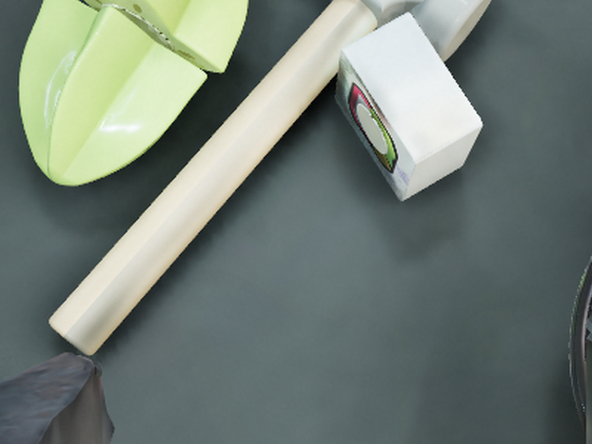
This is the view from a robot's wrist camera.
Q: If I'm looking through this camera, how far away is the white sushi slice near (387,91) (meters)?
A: 0.292 meters
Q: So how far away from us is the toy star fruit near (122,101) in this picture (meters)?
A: 0.296 meters
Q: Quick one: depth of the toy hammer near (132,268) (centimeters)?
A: 30.0 centimeters
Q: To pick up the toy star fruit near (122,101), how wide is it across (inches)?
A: 1.7 inches
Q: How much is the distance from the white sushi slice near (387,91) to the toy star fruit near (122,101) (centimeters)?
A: 7.1 centimeters
